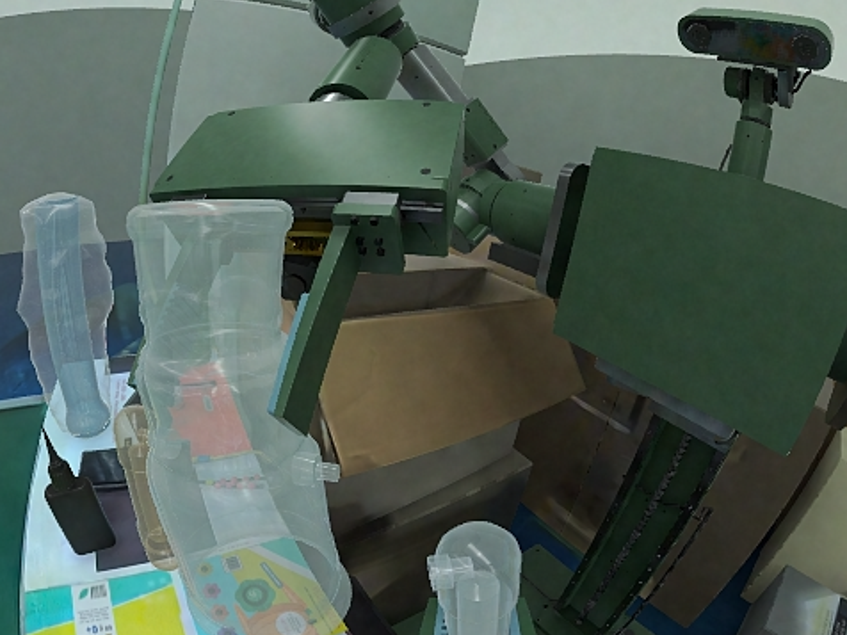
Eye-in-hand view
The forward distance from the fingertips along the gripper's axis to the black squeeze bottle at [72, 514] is 124 millimetres.
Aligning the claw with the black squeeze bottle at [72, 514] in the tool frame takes 392 millimetres left and 69 millimetres down.
